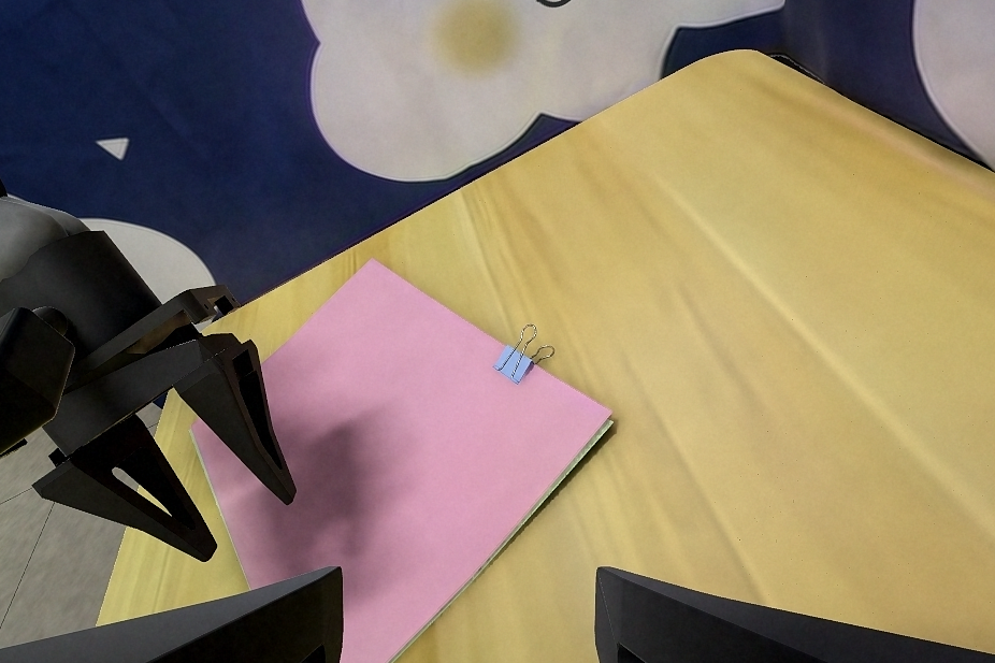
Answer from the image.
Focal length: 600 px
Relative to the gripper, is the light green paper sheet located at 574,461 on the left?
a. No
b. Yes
a.
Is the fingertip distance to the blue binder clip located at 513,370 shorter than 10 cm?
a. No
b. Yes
a.
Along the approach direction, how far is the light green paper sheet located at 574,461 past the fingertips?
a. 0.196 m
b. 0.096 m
a.
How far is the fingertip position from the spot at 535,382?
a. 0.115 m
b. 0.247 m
b.
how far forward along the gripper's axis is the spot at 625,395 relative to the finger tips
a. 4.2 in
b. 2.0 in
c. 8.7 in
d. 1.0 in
c.
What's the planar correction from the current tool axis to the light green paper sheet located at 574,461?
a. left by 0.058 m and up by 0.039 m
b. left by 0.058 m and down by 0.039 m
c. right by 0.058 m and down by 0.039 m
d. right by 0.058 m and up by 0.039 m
c.
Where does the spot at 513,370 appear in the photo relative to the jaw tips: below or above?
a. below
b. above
b.
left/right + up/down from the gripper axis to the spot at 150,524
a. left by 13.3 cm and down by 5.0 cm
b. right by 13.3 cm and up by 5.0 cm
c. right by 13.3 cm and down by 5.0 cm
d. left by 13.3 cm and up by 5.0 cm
a.
